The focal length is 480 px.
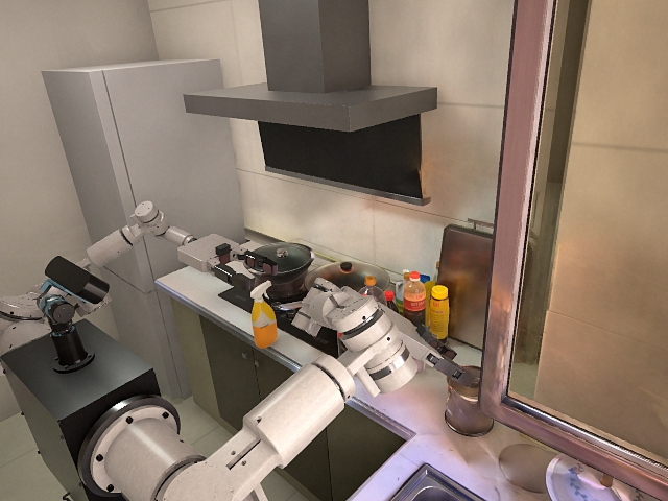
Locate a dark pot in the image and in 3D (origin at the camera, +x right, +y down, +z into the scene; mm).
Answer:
(278,280), at (-234, 124, 2004)

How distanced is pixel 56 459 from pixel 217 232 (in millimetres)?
1755

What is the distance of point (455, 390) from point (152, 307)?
1.675 m

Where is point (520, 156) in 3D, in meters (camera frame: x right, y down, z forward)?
(0.332, -0.168, 0.853)

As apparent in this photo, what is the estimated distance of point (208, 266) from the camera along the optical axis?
4.666 ft

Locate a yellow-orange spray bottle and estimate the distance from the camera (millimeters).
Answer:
[267,331], 1729 millimeters

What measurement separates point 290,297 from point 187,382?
1.039m

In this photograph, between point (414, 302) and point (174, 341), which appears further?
point (174, 341)

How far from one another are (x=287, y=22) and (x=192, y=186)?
106.0cm

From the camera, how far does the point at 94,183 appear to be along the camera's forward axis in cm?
233.3

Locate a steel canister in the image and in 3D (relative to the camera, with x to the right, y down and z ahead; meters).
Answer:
[461, 412], at (0.347, 0.441, 1.302)

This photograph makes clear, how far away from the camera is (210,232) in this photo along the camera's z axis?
2547 millimetres

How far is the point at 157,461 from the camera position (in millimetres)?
721

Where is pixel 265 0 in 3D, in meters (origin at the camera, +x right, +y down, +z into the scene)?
(-0.236, -0.863, 1.654)

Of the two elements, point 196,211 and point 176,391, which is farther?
point 176,391

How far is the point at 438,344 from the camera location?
1.320 m

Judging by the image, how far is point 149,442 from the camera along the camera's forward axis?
755mm

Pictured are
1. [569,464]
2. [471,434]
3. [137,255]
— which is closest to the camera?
[569,464]

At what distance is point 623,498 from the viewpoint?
3.244ft

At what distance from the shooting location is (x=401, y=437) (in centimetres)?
143.3
